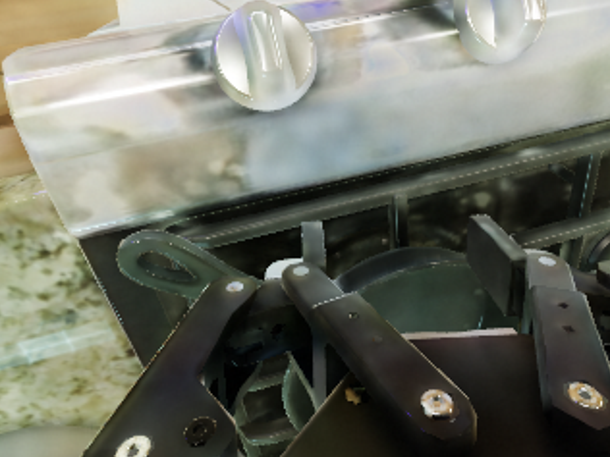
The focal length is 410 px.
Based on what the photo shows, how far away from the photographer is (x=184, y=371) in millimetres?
90

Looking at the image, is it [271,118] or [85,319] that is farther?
[85,319]

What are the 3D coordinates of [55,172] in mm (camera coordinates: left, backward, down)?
(113, -195, -30)

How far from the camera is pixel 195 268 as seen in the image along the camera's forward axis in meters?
0.187

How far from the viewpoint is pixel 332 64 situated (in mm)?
185

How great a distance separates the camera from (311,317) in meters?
0.104

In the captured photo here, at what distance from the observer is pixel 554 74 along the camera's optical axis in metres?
0.203

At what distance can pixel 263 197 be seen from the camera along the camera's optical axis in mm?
227

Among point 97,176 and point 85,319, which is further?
point 85,319

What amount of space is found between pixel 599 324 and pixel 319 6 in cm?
17.1

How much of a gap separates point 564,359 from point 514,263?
0.177 feet

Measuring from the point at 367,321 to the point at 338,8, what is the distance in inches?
6.18

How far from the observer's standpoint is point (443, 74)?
0.194 meters

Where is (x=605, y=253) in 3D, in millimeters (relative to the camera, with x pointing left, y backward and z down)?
(-250, -327, 16)

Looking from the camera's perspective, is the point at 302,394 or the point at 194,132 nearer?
the point at 194,132

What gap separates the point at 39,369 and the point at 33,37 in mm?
960

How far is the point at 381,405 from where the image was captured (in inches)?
3.12
